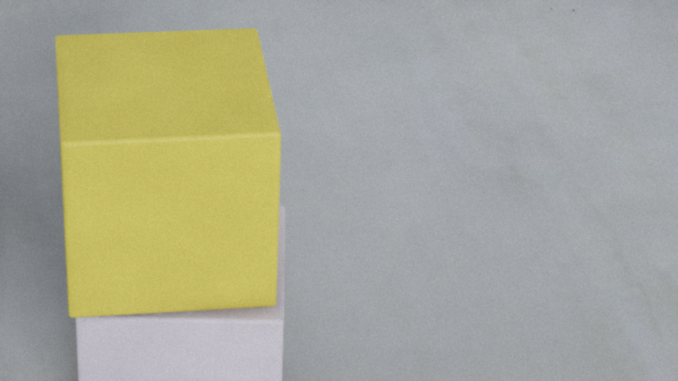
Prompt: Give the 3D distance separating the yellow cube located at x=138, y=165 and the surface at x=167, y=291.
A: 44 mm B: 122 mm C: 73 mm
Response: A

Prompt: Camera-to-surface at x=194, y=184 range?
A: 1072 mm B: 539 mm C: 271 mm D: 2134 mm
Response: B

Prompt: Please tell me the depth of the yellow cube located at x=138, y=165 as seen from the camera.
A: 533 mm B: 354 mm
Response: A

Prompt: I want to know how far the surface at x=530, y=220 is from the surface at x=464, y=294.
A: 179 mm B: 327 mm C: 97 mm D: 53 mm
Response: D

Prompt: Between the surface at x=593, y=240 and the surface at x=167, y=291, what's closest to the camera?
A: the surface at x=593, y=240 B: the surface at x=167, y=291
Response: B

Prompt: Please tell me whether the surface at x=464, y=294 or the surface at x=630, y=26 is farther from the camera.
A: the surface at x=630, y=26 B: the surface at x=464, y=294
Response: A

Prompt: If you measured straight from the surface at x=593, y=240 to the surface at x=286, y=347 with a ruler, what would you get?
A: 129 mm B: 234 mm
Response: A

